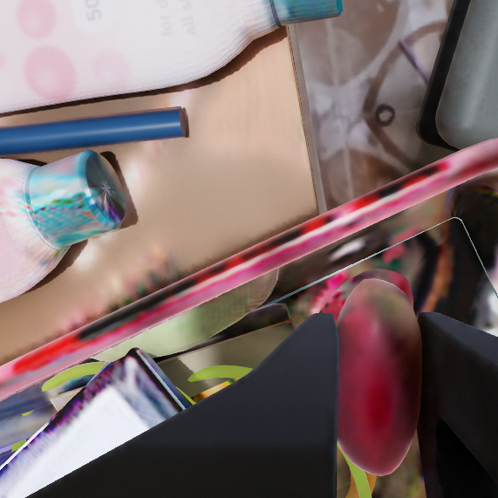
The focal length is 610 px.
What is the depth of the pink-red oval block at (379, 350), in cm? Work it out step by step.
Real size ≈ 2.6 cm
Edge pixels: (378, 279), (381, 476)
Apparent size = sqrt((381 - 378)^2 + (476 - 279)^2) = 197 px
Depth = focal length * real size / apparent size = 610 * 2.6 / 197 = 8.1 cm
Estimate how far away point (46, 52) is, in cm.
14.5
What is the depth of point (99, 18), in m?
0.142
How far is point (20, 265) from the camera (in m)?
0.146
